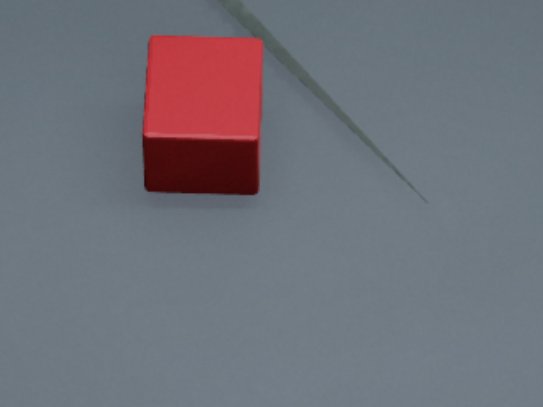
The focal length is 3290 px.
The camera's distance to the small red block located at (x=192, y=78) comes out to 0.681 meters.
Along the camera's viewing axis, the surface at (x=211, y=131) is 0.673 meters out.
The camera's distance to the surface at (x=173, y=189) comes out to 0.687 meters.
